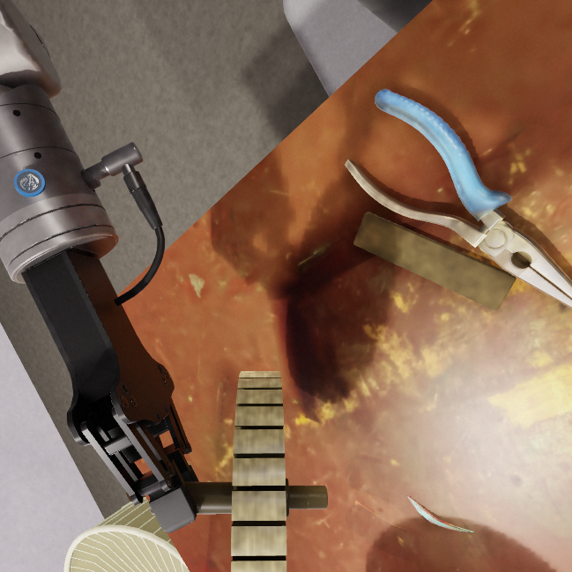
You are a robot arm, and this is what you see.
<question>Estimate depth: the slotted motor rotor at (265, 531). Tell me briefly.</question>
<answer>Along the camera's viewing axis, the slotted motor rotor at (265, 531) is 17.6 cm out.</answer>
<question>the blue handled pliers at (495, 228) further than 40 cm from cam
(yes/no)</question>
<answer>no</answer>
<question>distance from camera to the surface at (246, 403)? Tell me briefly.</question>
<answer>The camera sees the surface at (246, 403) at a depth of 20.9 cm.</answer>
<question>In this picture, how far from the camera is the surface at (437, 242)? Tell me briefly.</question>
<answer>The camera sees the surface at (437, 242) at a depth of 28.4 cm.</answer>
